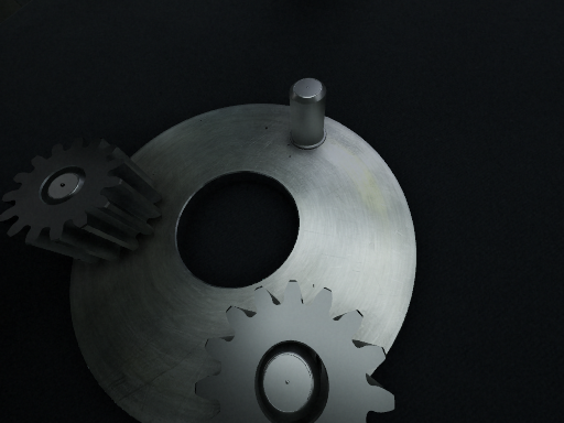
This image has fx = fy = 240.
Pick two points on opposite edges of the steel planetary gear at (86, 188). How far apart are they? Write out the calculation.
Actual span ≈ 4.4 cm
Edges: (67, 256), (101, 137)
Span in pixels = √((101 − 67)² + (256 − 137)²) = 124 px
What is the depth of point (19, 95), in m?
0.165
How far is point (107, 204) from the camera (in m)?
0.076
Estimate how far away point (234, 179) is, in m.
0.113
